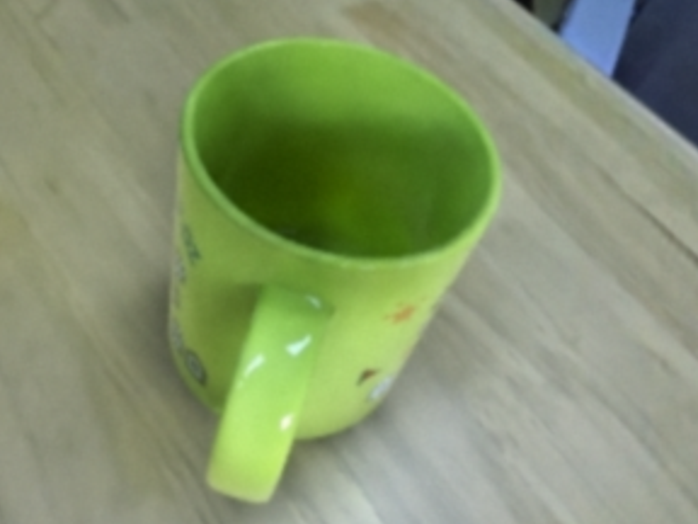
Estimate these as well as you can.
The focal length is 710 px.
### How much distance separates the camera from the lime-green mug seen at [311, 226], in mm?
Approx. 271 mm.

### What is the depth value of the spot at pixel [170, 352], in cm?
Approx. 24.1 cm.

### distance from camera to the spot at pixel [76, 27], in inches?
Approx. 13.1 in.

